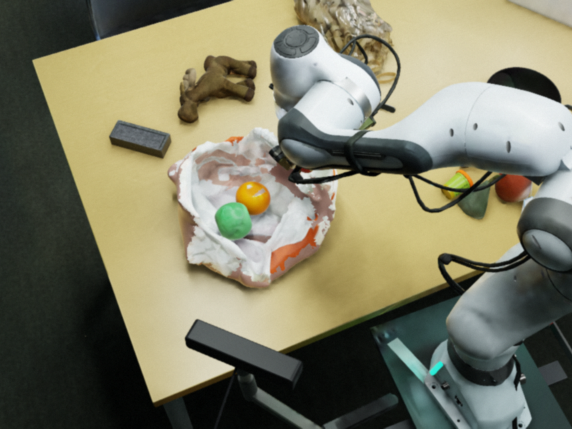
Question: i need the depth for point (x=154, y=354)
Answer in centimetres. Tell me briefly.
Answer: It's 145cm away.

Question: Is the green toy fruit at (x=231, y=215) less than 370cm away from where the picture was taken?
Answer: yes

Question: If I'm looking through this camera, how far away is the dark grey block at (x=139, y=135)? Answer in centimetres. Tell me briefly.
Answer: It's roughly 168cm from the lens.

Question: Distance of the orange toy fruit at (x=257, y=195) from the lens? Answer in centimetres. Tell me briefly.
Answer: Estimated at 156cm.

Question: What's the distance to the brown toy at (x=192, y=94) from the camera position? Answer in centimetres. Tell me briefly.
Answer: That's 171cm.

